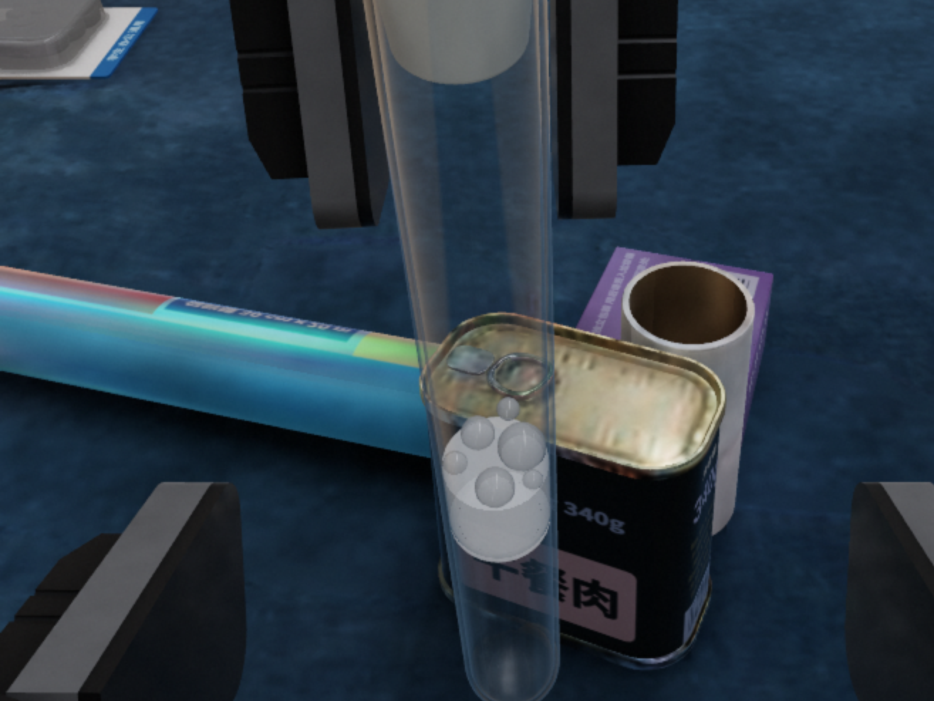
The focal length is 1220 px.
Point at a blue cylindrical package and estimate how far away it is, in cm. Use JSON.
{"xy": [168, 339], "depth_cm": 49.2}
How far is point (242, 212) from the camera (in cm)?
64.3
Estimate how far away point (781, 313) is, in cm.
56.2
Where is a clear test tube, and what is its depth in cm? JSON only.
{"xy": [465, 191], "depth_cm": 14.5}
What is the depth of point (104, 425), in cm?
50.9
